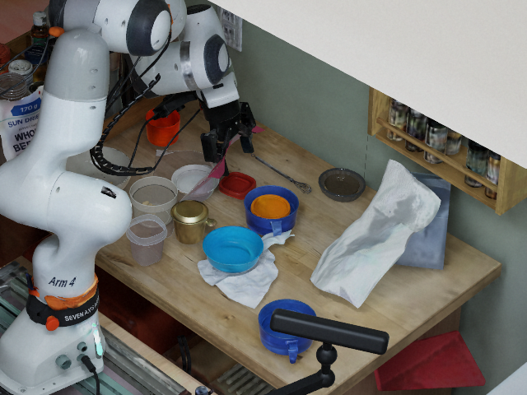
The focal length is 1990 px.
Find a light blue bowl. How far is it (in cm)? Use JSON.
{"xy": [224, 252], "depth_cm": 383.0}
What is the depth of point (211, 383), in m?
4.035
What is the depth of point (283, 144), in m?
4.113
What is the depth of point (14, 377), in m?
3.522
